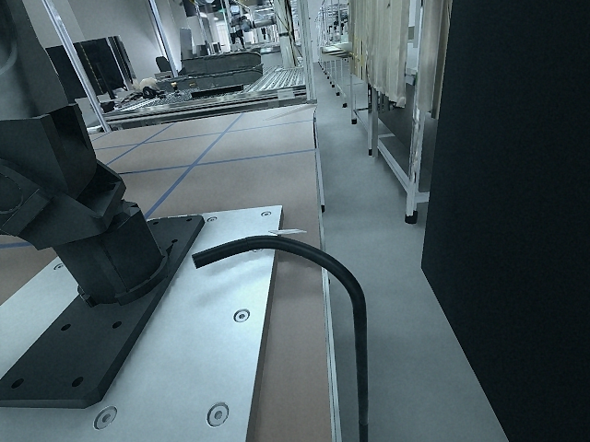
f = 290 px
Where along the depth axis is the point at (526,180), counting from the camera, in millimetres? Leave out the unit. 603
Range to the point at (183,133), in millimetres? Leave out the unit. 830
Give me the range from the camera to the point at (246,232). [millimetres] Leave out the unit. 303
What is the range offset of the point at (338,288) behind the point at (379,342), in millimetres? Leave out the unit. 253
Which is more close to camera, the point at (414,423) or the point at (89,165)? point at (89,165)
